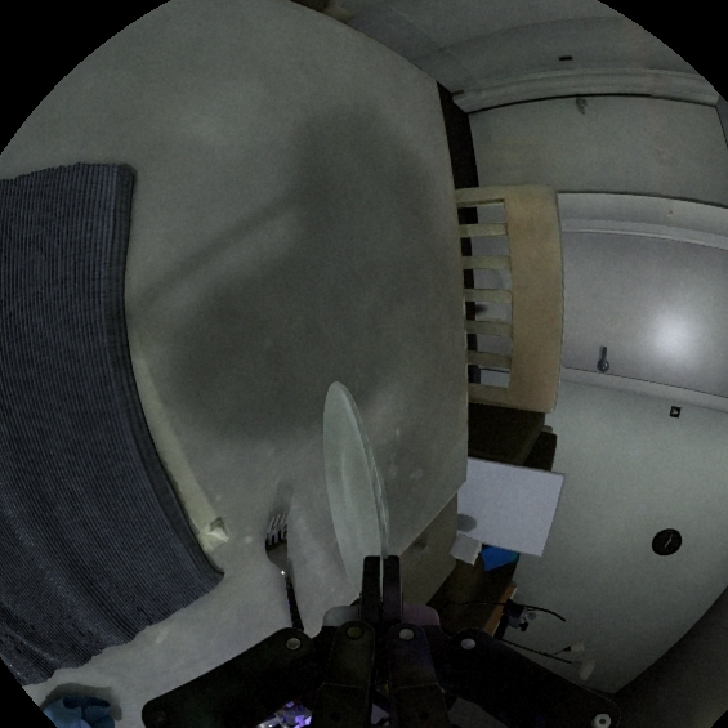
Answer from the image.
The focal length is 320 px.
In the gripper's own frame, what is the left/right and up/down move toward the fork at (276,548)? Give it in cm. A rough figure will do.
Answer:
left: 10 centimetres, down: 9 centimetres
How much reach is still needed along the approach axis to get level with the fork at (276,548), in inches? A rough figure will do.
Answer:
~5 inches
